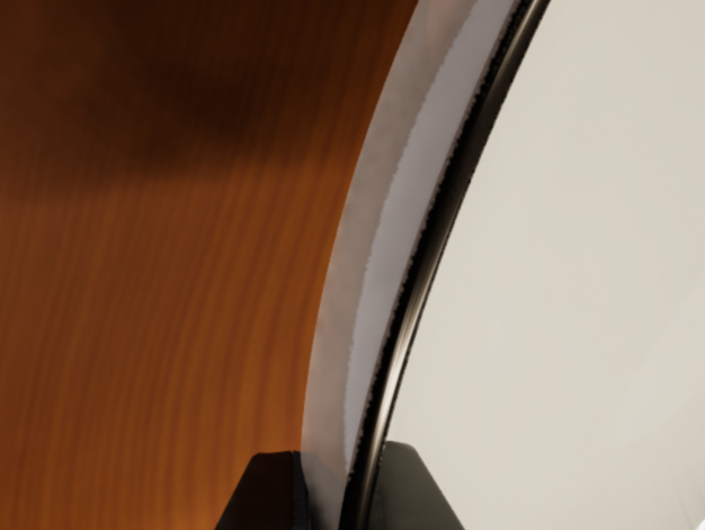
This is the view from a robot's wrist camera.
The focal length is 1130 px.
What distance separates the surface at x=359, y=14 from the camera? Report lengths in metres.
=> Approx. 0.216 m.
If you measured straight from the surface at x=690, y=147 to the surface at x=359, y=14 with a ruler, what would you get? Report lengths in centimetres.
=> Approx. 8.4 cm.
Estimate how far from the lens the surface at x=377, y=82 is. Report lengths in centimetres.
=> Approx. 23.0 cm.
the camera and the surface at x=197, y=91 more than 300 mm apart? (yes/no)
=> No.
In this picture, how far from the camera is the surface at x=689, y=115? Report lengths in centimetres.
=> Approx. 14.7 cm.
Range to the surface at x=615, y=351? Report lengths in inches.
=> Approx. 6.4 in.
